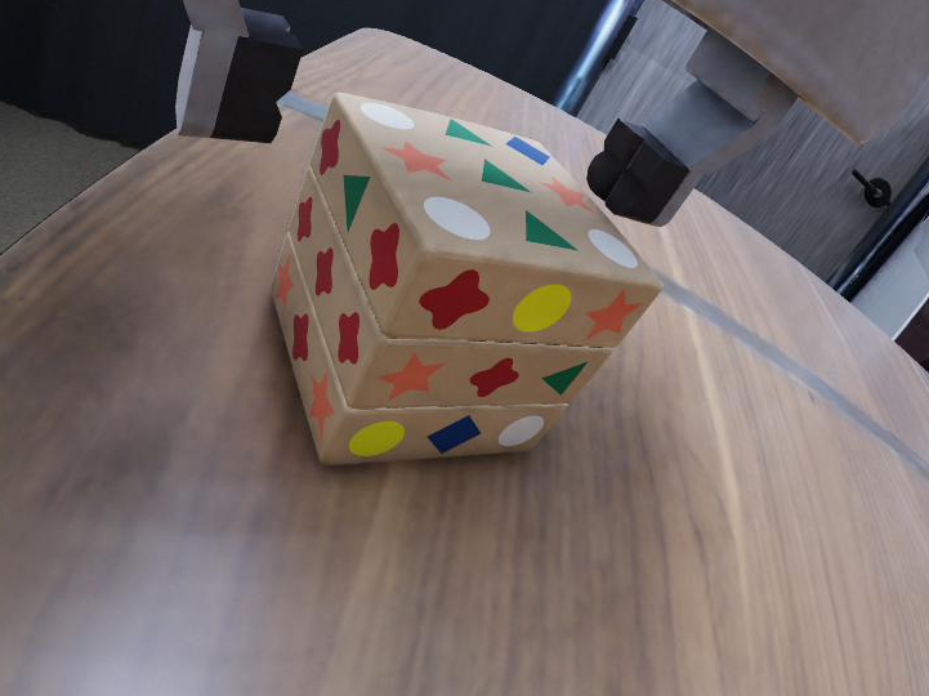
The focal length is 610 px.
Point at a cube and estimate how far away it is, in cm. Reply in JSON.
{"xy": [470, 326], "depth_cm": 10.2}
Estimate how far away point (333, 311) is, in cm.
11.5
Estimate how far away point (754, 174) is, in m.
1.367
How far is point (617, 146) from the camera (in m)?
0.120
